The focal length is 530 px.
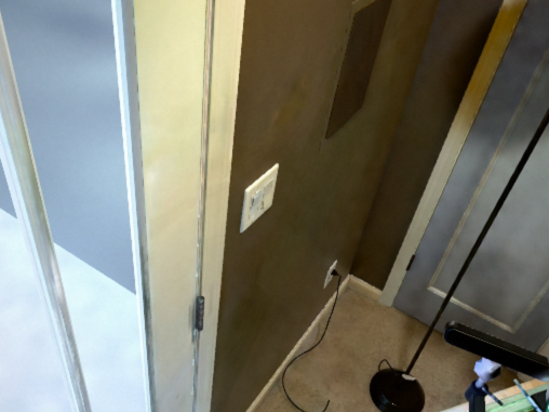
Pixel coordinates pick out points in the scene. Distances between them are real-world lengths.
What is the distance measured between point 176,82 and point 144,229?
0.728 ft

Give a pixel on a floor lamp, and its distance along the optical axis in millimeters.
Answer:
[393, 394], 2044 millimeters

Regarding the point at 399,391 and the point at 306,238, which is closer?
the point at 306,238

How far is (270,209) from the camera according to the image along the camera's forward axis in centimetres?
117.9

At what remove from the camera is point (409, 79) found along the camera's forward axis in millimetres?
1752

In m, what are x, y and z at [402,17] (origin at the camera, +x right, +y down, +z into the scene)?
(0.335, -0.492, 1.389)

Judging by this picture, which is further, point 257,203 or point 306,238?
point 306,238

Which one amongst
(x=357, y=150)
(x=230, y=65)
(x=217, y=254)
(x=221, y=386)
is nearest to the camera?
(x=230, y=65)

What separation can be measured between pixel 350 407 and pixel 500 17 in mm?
1471

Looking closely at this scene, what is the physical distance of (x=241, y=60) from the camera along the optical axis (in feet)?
2.59

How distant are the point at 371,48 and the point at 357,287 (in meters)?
1.43

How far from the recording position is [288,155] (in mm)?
1124

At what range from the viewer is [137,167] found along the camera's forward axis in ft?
2.28

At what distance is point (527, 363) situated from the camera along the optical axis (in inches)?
31.26

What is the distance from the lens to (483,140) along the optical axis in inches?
70.13

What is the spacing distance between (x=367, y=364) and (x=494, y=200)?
85.1cm

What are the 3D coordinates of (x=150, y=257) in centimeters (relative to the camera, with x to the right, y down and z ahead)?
(-19.2, 8.1, 81.9)

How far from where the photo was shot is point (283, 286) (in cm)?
156.6
